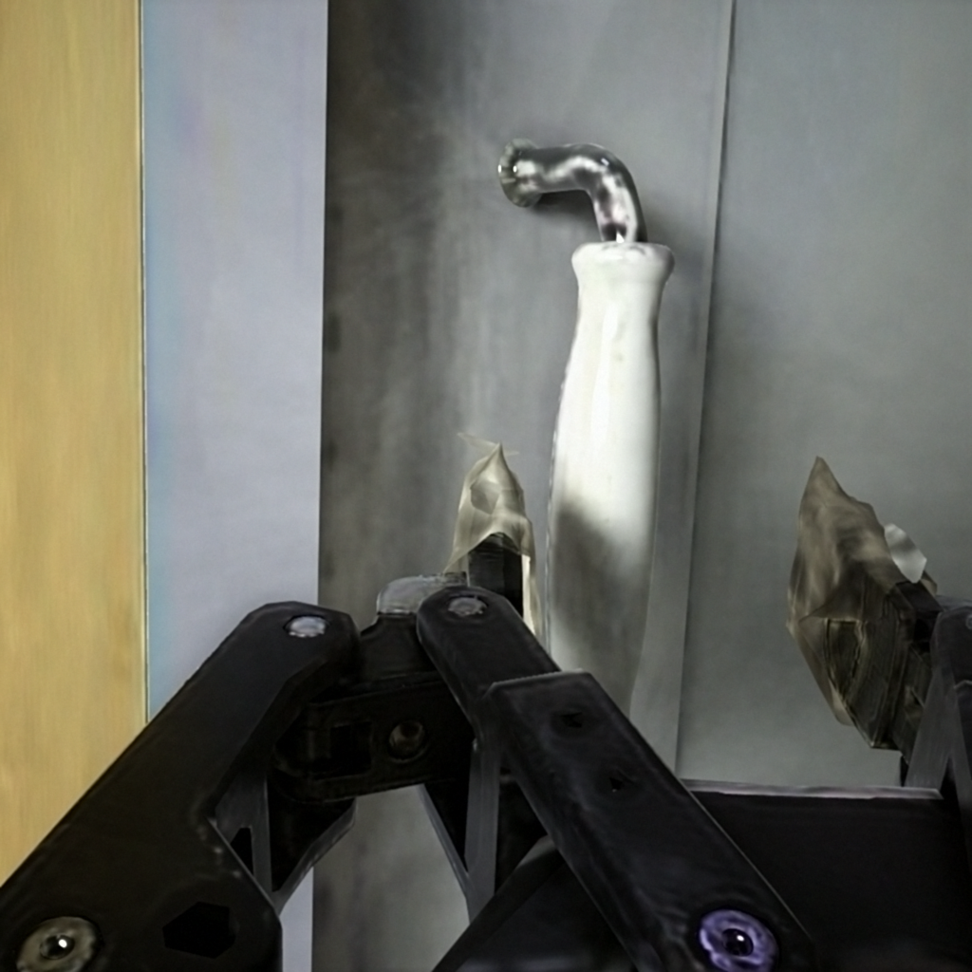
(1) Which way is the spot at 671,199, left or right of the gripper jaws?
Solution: right
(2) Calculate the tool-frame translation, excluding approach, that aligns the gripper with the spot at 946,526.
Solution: right by 14.7 cm, then down by 8.5 cm
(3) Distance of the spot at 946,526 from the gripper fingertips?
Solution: 24.8 cm
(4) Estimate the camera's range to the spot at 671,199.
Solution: 23.2 cm
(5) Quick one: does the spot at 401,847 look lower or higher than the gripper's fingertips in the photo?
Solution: lower
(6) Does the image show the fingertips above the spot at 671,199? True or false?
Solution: false
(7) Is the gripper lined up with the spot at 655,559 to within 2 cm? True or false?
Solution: false
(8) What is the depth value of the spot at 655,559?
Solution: 24.7 cm
